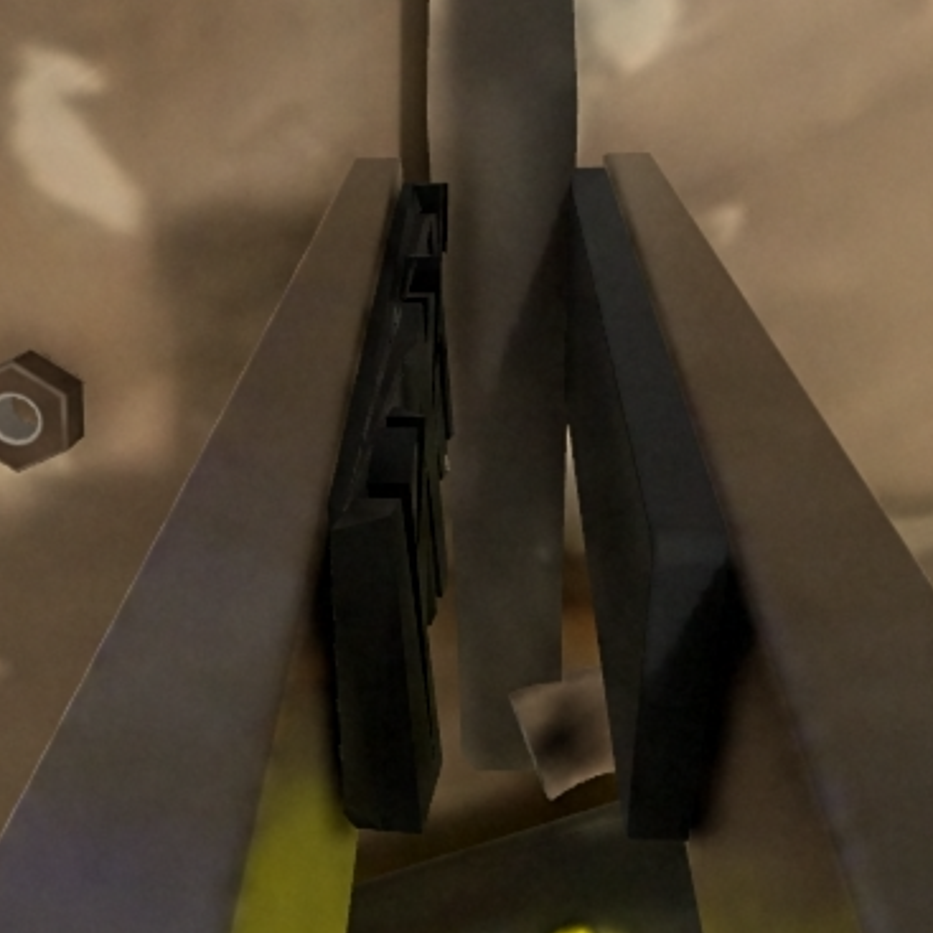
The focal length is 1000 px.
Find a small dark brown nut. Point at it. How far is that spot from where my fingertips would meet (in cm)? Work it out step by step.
Where the fingertips would meet: pixel (503, 273), depth: about 8.4 cm
Small dark brown nut: pixel (64, 408), depth: about 10.6 cm
Forward = object depth - fingertip depth = 10.6 - 8.4 = 2.2 cm
Right of the fingertips: about -4.6 cm
Down from the fingertips: about 1.1 cm
Straight-line distance = sqrt(forward^2 + right^2 + down^2) = sqrt(2.2^2 + (-4.6)^2 + 1.1^2) = 5.2 cm
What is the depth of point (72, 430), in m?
0.108
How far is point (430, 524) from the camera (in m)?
0.062
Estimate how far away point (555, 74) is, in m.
0.074
